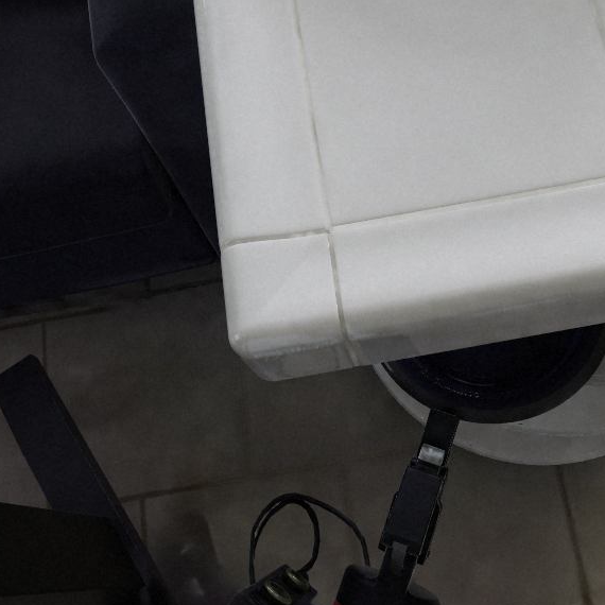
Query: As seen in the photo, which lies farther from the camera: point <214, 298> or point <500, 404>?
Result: point <214, 298>
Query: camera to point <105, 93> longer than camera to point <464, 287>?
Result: yes
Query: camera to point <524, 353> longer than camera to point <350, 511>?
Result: no
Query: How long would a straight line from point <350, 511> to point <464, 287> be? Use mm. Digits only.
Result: 949
